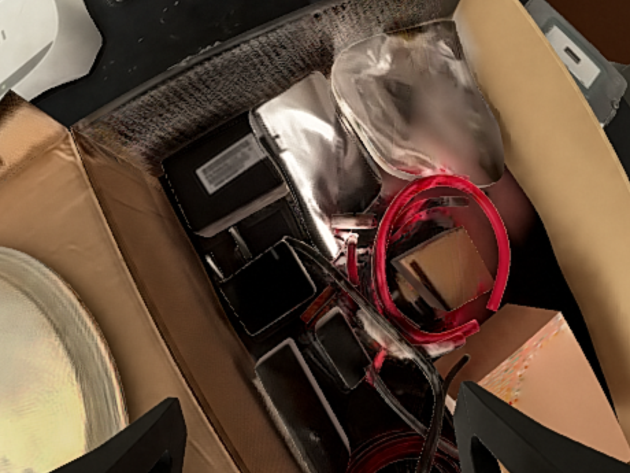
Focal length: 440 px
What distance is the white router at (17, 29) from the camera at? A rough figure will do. ~0.28 metres.
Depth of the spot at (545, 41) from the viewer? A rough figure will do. ~0.17 metres.
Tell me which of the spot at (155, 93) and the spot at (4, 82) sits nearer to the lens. The spot at (155, 93).
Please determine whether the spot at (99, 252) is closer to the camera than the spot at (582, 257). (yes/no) Yes.
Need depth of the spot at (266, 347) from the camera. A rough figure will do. ~0.26 metres.
